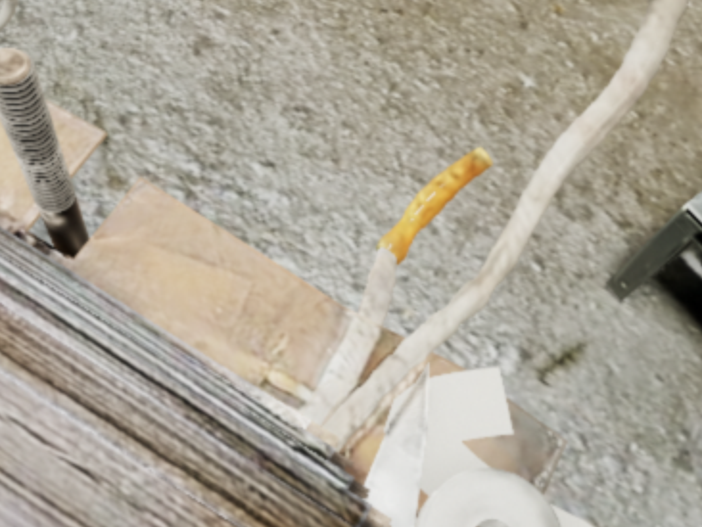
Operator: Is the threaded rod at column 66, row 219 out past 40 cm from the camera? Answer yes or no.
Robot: no
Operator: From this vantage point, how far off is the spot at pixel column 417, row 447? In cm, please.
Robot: 23.7 cm
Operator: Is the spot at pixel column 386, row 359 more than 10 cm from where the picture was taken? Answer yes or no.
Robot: yes
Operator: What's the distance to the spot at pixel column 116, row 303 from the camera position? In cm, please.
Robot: 21.2 cm
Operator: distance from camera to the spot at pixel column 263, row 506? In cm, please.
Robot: 16.0 cm
